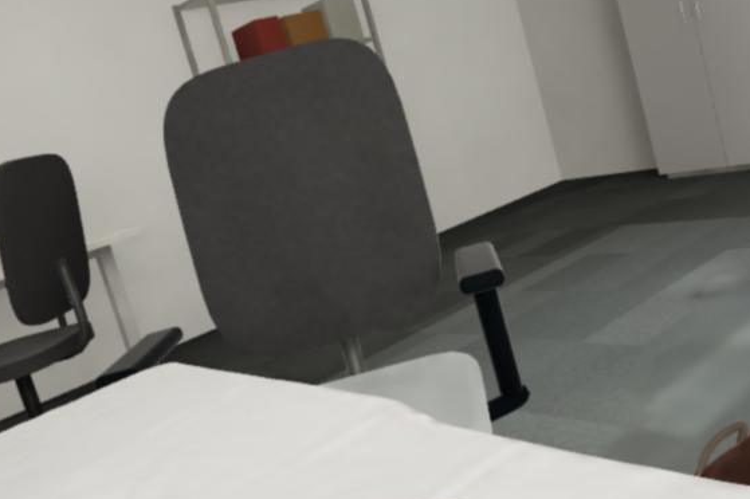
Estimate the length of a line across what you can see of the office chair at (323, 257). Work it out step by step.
Actual span ≈ 45.7 cm
Edges: (201, 292), (435, 227)
Span in the image = sqrt((435 - 201)^2 + (292 - 227)^2) = 243 px
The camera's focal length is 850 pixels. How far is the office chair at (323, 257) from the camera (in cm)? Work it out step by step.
Depth = focal length * actual span / span in the image = 850 * 45.7 / 243 = 159.9 cm
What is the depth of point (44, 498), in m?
0.705
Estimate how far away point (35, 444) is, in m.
0.869
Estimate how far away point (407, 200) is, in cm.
159.4
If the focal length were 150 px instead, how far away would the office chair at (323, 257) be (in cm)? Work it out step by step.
Depth = focal length * actual span / span in the image = 150 * 45.7 / 243 = 28.2 cm
